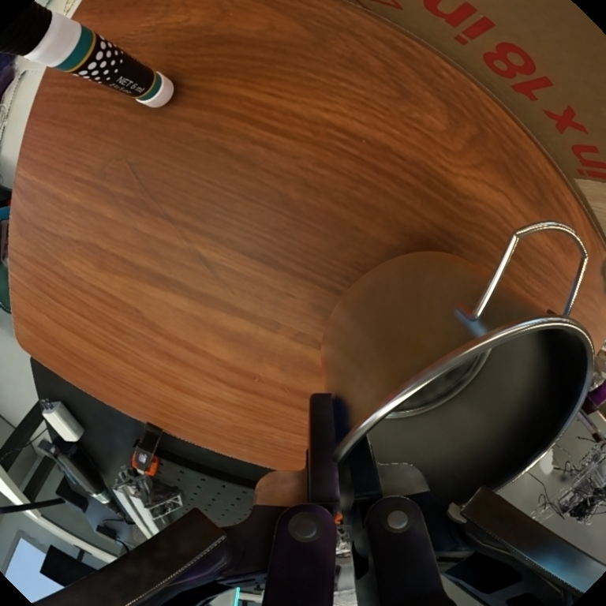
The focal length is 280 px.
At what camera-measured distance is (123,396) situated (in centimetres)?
19.5

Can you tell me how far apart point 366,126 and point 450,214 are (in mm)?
68

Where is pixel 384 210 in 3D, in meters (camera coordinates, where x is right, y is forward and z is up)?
(0.044, 0.139, 0.050)

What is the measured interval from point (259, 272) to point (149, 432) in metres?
0.184

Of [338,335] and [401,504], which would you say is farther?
[338,335]

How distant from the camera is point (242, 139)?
0.123 metres

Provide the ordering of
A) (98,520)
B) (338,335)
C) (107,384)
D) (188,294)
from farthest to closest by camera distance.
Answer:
(98,520), (107,384), (188,294), (338,335)

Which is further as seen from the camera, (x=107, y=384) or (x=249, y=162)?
(x=107, y=384)

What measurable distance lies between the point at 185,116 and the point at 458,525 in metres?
0.189

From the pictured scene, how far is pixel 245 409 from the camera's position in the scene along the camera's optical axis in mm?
197

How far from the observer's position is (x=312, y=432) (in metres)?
0.067

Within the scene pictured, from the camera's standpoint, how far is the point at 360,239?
14.6 centimetres

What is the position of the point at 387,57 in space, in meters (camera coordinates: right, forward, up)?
(0.045, 0.103, 0.130)

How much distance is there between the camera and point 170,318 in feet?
0.538

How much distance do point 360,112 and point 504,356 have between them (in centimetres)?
14.1

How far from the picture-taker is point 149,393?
7.56 inches

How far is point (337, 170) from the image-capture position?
131 mm
